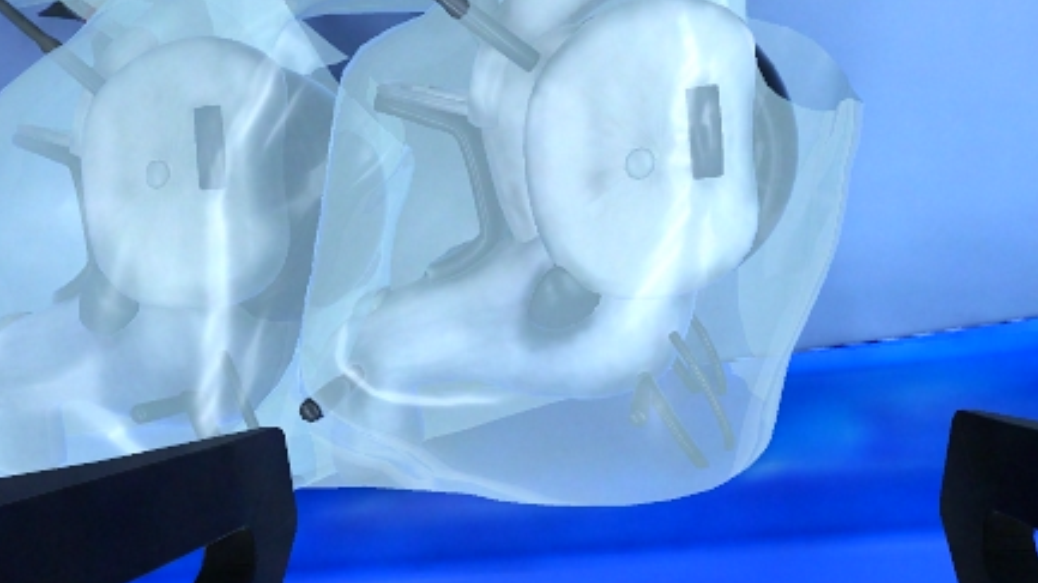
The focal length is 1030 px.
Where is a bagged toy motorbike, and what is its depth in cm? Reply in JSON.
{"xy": [595, 241], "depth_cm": 17.8}
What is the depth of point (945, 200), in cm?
23.5
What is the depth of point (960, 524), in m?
0.122
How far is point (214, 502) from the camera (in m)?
0.106
